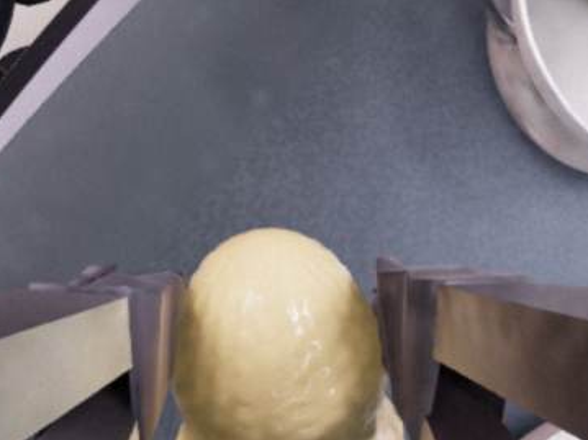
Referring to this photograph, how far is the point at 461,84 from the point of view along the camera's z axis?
0.888ft

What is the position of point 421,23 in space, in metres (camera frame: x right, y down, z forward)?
(0.056, -0.085, 0.272)

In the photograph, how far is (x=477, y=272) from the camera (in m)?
0.076

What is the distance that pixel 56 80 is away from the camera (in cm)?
26.5

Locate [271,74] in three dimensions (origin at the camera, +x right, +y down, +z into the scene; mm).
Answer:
(-9, -61, 268)

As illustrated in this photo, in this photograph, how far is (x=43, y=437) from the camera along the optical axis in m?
0.071

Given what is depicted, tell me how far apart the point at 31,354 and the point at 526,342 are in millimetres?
38

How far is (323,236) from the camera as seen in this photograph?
0.862 feet

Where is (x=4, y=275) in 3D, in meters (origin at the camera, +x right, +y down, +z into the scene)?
(-0.122, 0.025, 0.256)

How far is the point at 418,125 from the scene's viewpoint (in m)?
0.268

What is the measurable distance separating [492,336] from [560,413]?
0.044 ft

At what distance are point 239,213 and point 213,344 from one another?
178mm

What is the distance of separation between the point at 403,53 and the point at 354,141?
0.045 metres

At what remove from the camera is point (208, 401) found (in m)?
0.086

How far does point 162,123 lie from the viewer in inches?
10.40

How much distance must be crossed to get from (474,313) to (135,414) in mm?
42

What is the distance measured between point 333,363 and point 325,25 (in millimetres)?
212

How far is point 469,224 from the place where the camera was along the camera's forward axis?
0.871 ft
